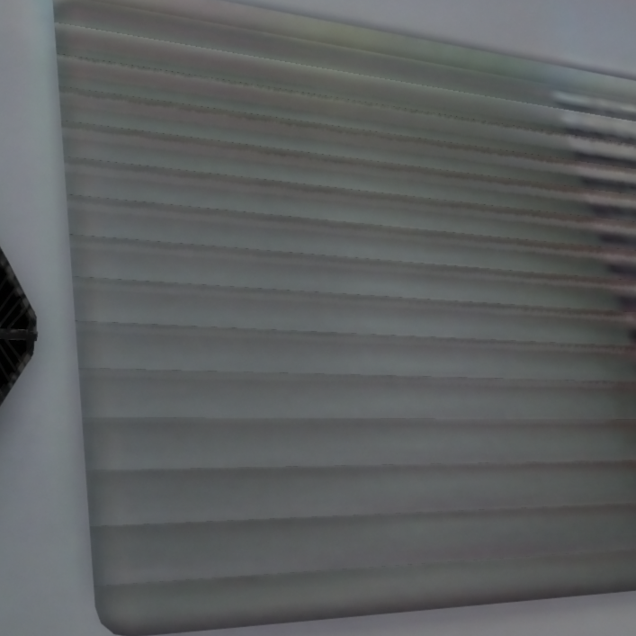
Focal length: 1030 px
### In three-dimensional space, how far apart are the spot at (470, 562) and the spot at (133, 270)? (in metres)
0.103

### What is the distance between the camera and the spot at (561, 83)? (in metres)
0.354

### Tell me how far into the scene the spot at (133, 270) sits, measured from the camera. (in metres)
0.243

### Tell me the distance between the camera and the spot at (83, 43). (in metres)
0.279

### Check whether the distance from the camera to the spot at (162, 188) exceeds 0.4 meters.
no

